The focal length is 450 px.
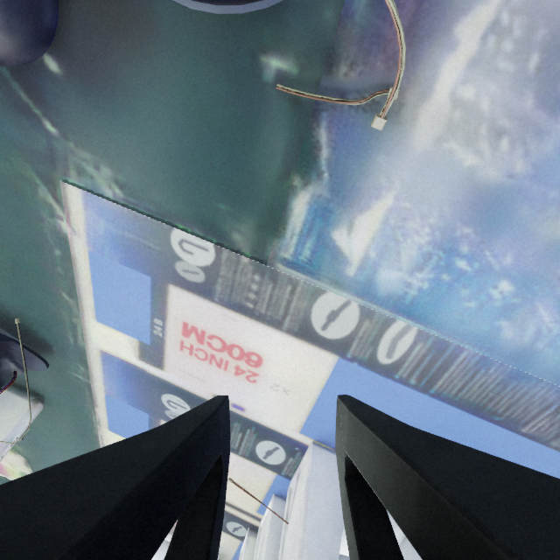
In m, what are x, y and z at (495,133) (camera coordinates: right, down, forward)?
(0.088, -0.060, 0.182)

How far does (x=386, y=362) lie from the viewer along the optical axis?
0.288 meters

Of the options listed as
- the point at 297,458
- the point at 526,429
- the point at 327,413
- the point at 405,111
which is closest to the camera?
the point at 405,111

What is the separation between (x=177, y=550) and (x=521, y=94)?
18.7 centimetres

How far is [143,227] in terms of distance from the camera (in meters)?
0.286

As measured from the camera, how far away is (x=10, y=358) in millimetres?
438

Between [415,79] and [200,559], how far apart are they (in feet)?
0.587

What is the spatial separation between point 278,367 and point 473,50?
23.3 cm

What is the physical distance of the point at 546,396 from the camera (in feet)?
0.853

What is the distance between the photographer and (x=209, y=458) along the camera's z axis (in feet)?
0.258

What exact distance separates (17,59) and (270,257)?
0.165 m

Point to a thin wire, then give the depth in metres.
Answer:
(381,93), 0.184 metres

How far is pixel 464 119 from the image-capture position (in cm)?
18.3

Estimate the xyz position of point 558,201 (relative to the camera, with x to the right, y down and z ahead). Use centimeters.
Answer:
(11.9, -3.3, 19.1)

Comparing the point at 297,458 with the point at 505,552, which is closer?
the point at 505,552

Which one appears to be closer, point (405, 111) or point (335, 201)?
point (405, 111)

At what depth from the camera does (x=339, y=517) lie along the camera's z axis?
0.339 meters

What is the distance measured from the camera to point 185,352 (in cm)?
35.9
